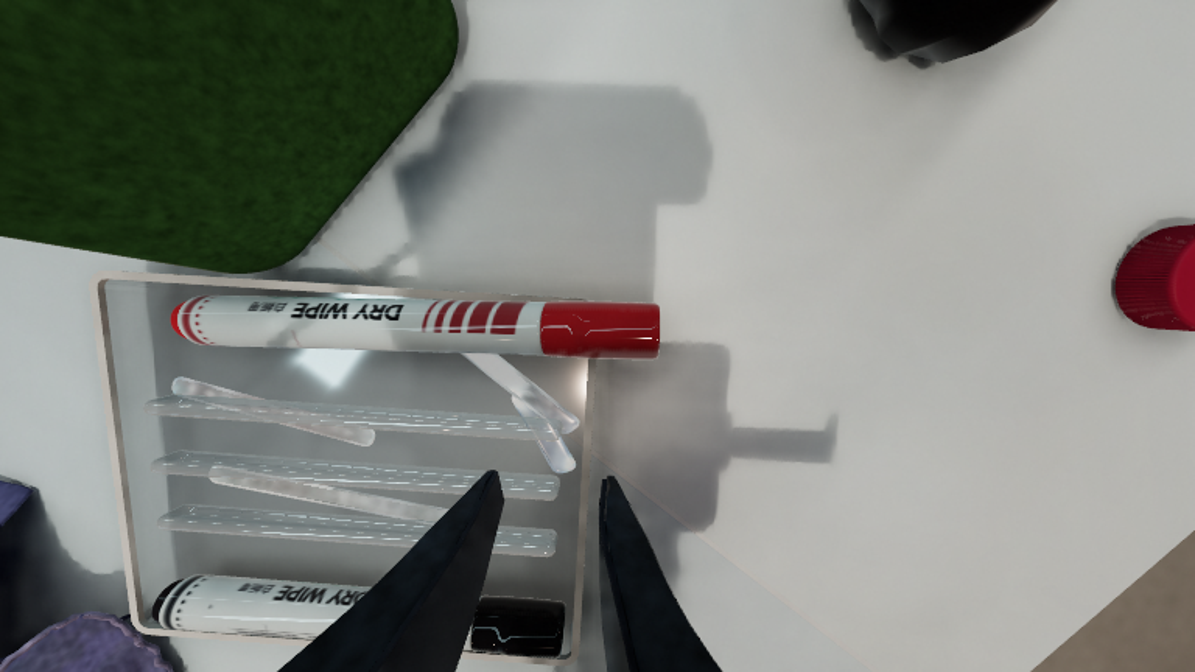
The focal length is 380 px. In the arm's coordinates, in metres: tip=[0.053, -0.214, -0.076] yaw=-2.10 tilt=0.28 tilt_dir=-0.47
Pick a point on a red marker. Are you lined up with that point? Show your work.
Red marker: pixel (638, 336)
Where the gripper would land: (560, 456)
Offset right in the image: about 0.022 m
Offset up in the image: about 0.045 m
Image right, in the arm's axes = (cos(yaw), sin(yaw)) = (cos(-2.10), sin(-2.10)) = (-0.505, -0.863)
Image up, in the arm's axes = (-sin(yaw), cos(yaw)) = (0.863, -0.505)
Move = offset right * image right + offset up * image up = 0.022 * (-0.505, -0.863) + 0.045 * (0.863, -0.505) = (0.028, -0.042) m
New position = tip + move = (0.053, -0.214) + (0.028, -0.042) = (0.081, -0.256) m
Length of the move = sqrt(0.028^2 + (-0.042)^2) = 0.050 m
Lined up (within 0.02 m)? 0.050 >= 0.02, so no
